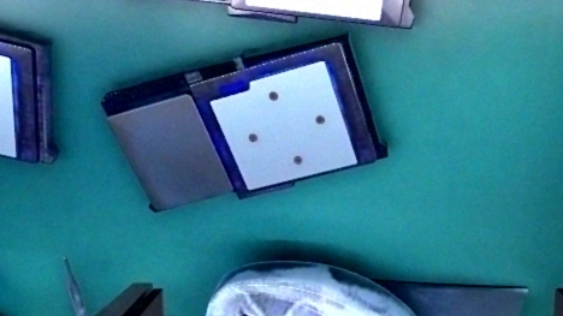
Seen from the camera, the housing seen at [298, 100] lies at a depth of 240 millimetres.
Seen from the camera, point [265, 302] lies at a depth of 268 millimetres.
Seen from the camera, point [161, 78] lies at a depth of 252 millimetres.
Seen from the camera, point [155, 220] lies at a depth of 299 millimetres.
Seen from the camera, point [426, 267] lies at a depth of 284 millimetres.
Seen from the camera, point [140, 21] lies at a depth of 251 millimetres.
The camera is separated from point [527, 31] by 223 millimetres.
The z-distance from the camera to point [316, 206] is 278 millimetres.
